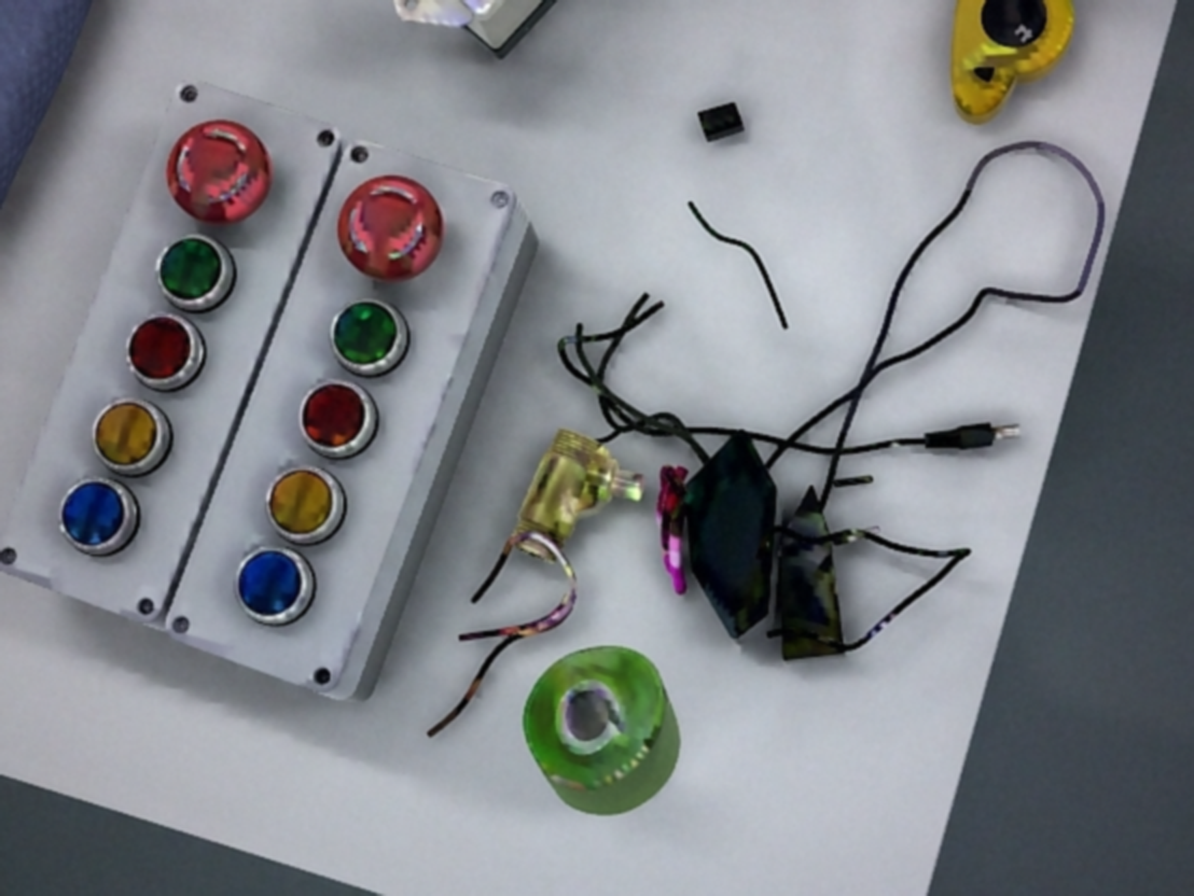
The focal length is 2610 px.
Could you tell me the width of the grey button box located at (303, 512)?

About 8.8 cm.

wondering how long the grey button box located at (303, 512) is

About 20.4 cm.

is the green roll located at (597, 755) over 10 cm wide
Answer yes or no.

No.

How far off is the green roll located at (597, 755) from whoever took this picture?

About 94.4 cm.

